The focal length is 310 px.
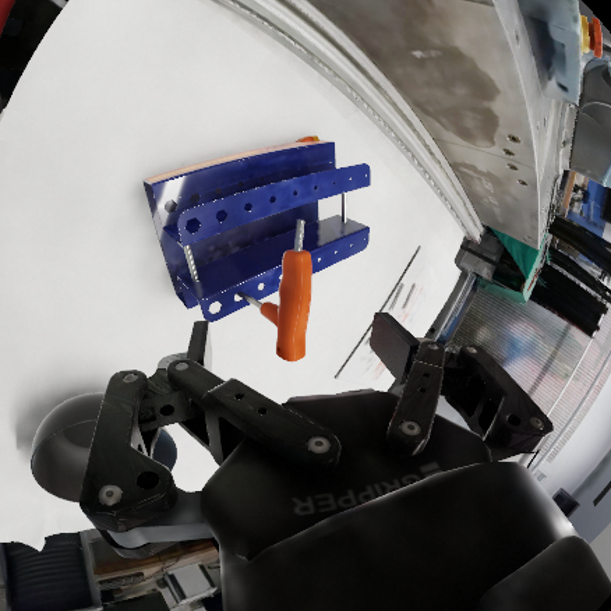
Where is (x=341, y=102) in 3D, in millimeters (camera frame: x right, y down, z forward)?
(50, -235, 309)

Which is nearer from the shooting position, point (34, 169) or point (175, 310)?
point (34, 169)

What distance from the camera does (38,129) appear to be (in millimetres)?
140

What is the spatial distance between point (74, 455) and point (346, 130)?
20.63 inches

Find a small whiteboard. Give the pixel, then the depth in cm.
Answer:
(413, 311), 68.0 cm

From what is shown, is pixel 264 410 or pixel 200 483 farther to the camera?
pixel 200 483

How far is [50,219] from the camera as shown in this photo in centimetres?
17.9

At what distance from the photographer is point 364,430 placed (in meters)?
0.082

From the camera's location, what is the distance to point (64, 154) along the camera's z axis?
16.5 centimetres

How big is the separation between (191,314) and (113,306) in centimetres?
8.7

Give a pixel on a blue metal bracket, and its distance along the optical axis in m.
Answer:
[237, 214], 0.208 m

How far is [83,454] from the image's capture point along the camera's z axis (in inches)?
11.28

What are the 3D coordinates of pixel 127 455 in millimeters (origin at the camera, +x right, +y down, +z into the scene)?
(-43, 37, 61)

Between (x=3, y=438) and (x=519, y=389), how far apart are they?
0.430 metres

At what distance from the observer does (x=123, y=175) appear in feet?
0.677

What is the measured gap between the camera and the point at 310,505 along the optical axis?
58 millimetres

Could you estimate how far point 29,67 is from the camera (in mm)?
110

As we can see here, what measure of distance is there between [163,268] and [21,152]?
6.71 inches

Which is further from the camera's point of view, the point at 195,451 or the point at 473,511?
the point at 195,451
